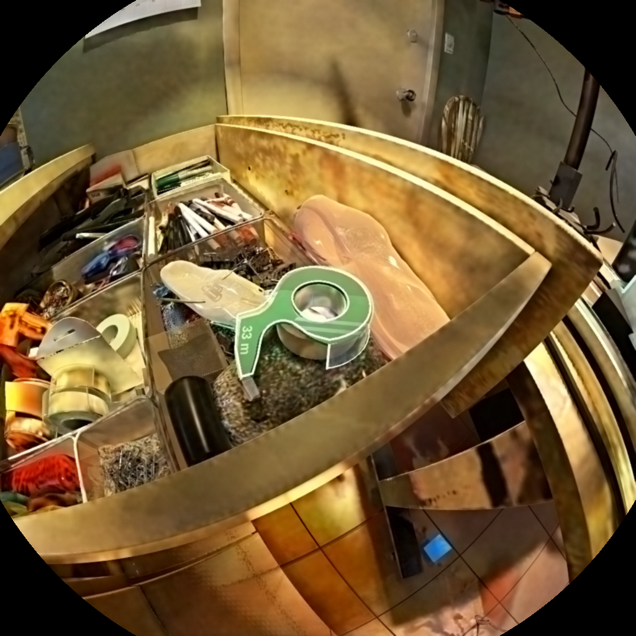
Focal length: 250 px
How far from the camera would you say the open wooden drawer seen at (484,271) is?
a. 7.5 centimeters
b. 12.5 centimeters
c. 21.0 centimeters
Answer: b
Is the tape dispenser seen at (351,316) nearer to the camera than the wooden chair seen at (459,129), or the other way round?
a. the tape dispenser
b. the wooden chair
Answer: a
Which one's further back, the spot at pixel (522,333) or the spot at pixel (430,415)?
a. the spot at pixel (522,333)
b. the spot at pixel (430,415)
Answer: b
